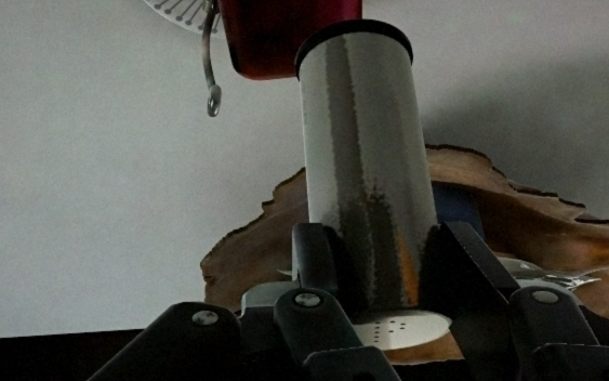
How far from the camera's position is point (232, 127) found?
1.253 feet

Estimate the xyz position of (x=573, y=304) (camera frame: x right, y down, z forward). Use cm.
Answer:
(4.8, 2.0, 12.6)

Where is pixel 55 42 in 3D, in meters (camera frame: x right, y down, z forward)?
(-0.116, -0.069, 0.320)

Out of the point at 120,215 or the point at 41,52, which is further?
the point at 120,215

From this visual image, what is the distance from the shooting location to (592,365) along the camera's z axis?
10.0 centimetres

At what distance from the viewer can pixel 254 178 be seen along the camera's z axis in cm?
42.5

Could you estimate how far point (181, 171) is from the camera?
413mm

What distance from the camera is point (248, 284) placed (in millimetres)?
441

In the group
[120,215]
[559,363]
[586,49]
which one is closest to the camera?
[559,363]

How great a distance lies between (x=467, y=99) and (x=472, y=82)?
0.013m

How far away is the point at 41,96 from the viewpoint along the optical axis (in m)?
0.350

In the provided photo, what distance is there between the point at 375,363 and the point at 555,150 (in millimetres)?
359

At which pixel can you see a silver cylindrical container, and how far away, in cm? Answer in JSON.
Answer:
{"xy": [360, 107], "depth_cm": 17.5}

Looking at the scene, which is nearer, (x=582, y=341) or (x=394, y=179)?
(x=582, y=341)

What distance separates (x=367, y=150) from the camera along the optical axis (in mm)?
169

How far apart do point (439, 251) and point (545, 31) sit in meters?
0.214

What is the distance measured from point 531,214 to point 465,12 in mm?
162

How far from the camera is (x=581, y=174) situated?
449 mm
